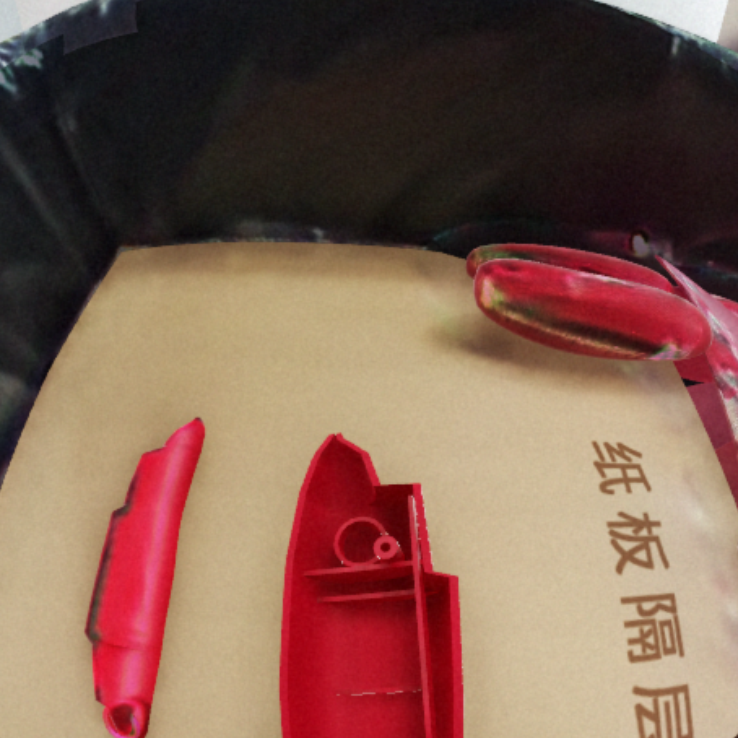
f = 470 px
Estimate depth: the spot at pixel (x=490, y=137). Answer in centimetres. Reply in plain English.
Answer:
Estimated at 21.2 centimetres.
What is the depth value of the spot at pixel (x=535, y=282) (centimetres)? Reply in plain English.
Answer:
It's about 19.2 centimetres away.
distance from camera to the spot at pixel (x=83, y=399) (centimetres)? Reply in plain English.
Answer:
Estimated at 20.0 centimetres.
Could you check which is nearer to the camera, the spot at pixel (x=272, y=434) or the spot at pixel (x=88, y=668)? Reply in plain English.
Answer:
Should be the spot at pixel (x=88, y=668).
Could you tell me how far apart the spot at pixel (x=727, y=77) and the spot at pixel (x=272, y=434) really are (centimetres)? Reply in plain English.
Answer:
About 28.6 centimetres, straight-line.
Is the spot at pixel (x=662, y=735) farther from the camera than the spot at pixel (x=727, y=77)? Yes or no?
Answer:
No.
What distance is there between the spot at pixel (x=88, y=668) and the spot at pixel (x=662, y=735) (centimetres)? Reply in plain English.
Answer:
roughly 20.4 centimetres
